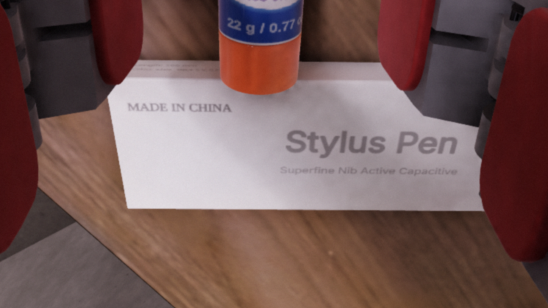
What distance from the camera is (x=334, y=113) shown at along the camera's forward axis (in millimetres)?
197

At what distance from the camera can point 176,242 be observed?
0.838ft

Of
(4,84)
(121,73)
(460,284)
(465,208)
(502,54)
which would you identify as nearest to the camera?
(4,84)

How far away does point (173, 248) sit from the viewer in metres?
0.258

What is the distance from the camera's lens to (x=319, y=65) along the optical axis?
199 millimetres

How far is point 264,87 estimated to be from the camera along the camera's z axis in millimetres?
179

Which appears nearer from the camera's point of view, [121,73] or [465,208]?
[121,73]

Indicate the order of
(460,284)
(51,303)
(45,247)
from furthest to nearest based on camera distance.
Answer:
1. (45,247)
2. (51,303)
3. (460,284)

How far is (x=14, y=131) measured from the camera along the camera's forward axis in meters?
0.075

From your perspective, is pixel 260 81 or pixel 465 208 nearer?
pixel 260 81

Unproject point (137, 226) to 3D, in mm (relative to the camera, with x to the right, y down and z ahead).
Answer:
(-61, 33, 249)

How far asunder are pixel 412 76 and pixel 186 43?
10.4 centimetres

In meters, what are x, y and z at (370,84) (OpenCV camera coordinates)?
(0.033, -0.024, 0.191)

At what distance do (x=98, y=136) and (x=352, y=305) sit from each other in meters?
0.152

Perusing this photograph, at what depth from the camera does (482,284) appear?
0.277m

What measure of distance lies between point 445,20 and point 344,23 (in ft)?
0.297

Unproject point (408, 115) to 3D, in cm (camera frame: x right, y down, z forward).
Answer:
(4.8, -1.4, 19.9)

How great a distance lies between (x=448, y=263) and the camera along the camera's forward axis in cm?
26.7

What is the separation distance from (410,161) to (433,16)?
0.107m

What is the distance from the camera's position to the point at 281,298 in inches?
11.00

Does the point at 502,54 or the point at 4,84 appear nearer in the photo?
the point at 4,84

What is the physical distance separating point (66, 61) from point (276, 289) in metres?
0.192
